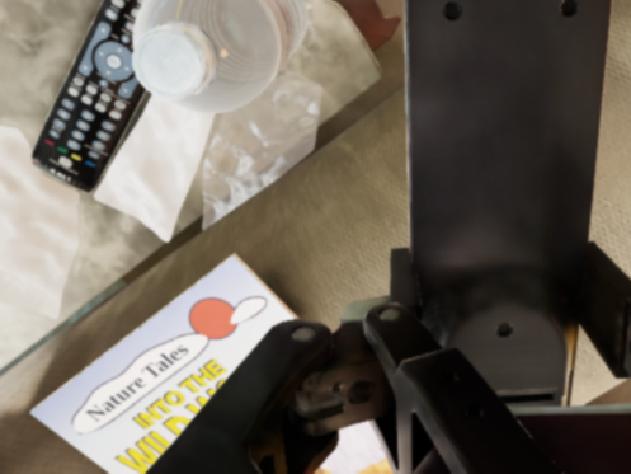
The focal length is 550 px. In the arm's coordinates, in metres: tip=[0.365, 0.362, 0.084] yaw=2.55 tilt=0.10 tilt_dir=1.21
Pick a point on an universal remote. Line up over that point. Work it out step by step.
Universal remote: pixel (102, 76)
Where the gripper would land: (433, 129)
Offset right in the picture ≈ -0.214 m
Offset up in the picture ≈ 0.023 m
Picture right, in the arm's axes = (cos(yaw), sin(yaw)) = (cos(2.55), sin(2.55)) = (-0.830, 0.558)
Picture up, in the arm's axes = (-sin(yaw), cos(yaw)) = (-0.558, -0.830)
Move = offset right × picture right + offset up × picture up = -0.214 × (-0.830, 0.558) + 0.023 × (-0.558, -0.830) = (0.165, -0.139) m
Target = tip + move = (0.365, 0.362) + (0.165, -0.139) = (0.530, 0.223) m
Length of the move = √(0.165² + (-0.139)²) = 0.216 m
Lined up before moving (within 0.02 m)? 0.216 ≥ 0.02, so no
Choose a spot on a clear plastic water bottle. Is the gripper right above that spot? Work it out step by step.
Clear plastic water bottle: pixel (252, 45)
Where the gripper would land: (433, 129)
Offset right in the picture ≈ -0.083 m
Offset up in the picture ≈ 0.059 m
Picture right, in the arm's axes = (cos(yaw), sin(yaw)) = (cos(2.55), sin(2.55)) = (-0.830, 0.558)
Picture up, in the arm's axes = (-sin(yaw), cos(yaw)) = (-0.558, -0.830)
Move = offset right × picture right + offset up × picture up = -0.083 × (-0.830, 0.558) + 0.059 × (-0.558, -0.830) = (0.036, -0.095) m
Target = tip + move = (0.365, 0.362) + (0.036, -0.095) = (0.401, 0.267) m
Length of the move = √(0.036² + (-0.095)²) = 0.102 m
Lined up (within 0.02 m)? 0.102 ≥ 0.02, so no
